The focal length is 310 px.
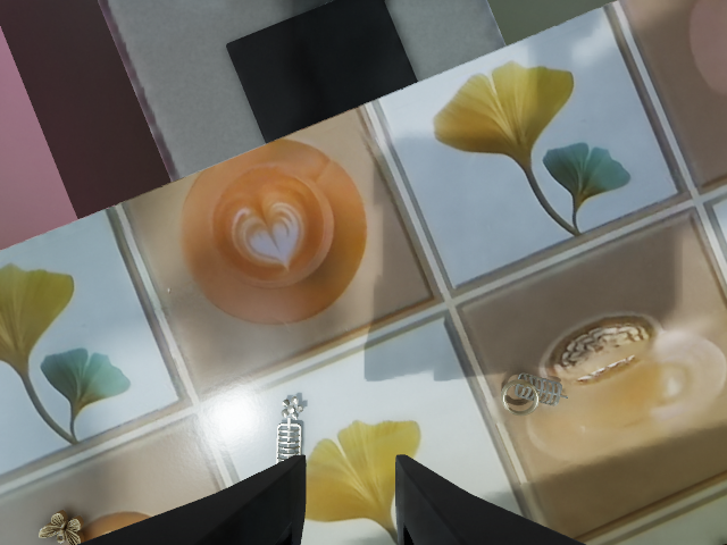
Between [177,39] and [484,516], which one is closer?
[484,516]

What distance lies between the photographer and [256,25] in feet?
1.236

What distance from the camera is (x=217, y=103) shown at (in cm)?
37.5

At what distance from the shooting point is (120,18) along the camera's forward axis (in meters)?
0.377

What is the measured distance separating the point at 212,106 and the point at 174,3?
0.441 ft

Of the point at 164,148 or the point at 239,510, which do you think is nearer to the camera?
the point at 239,510

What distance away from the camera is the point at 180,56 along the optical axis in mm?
376

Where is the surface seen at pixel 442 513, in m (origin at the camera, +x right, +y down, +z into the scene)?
(0.009, 0.029, 0.037)

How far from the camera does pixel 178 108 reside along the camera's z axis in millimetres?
375

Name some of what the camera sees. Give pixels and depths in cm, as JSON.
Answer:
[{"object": "small gold butterfly charm", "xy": [60, 516], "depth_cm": 11.2}, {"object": "small gold ring", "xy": [520, 413], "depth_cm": 11.0}, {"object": "silver hair clip", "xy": [294, 414], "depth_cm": 11.1}]

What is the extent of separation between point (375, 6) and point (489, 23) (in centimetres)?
14.2

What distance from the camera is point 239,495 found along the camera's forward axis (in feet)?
0.143

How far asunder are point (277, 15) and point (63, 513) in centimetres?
48.2

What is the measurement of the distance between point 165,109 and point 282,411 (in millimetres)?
420

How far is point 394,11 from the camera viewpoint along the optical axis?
37.8 centimetres

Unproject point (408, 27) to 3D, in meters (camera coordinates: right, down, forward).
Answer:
(0.055, -0.300, 0.377)

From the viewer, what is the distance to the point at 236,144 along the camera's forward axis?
14.76 inches
